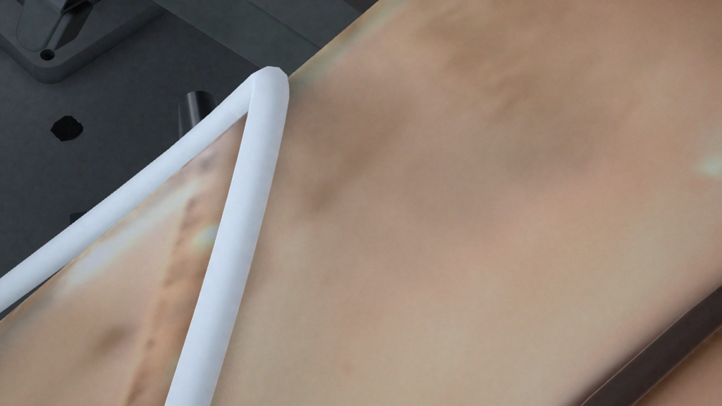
In camera coordinates, the long black cable at column 700, row 324 has a depth of 19.9 centimetres.
The distance from the camera to the point at column 371, row 32 is 22.9 centimetres.
Ranking the point at column 342, row 204 and the point at column 61, row 228 by depth, the farther comes out as the point at column 61, row 228.
The point at column 425, row 165 is at a depth of 21.6 centimetres.
The distance from the camera to the point at column 160, row 166 is 24.8 centimetres.
Along the camera's viewing axis, the point at column 316, row 390 is 19.4 centimetres out.
Along the camera's viewing axis, the point at column 298, row 98 is 22.1 centimetres out.
From the point at column 298, row 98 to the long black cable at column 700, row 324 it is 6.9 centimetres.
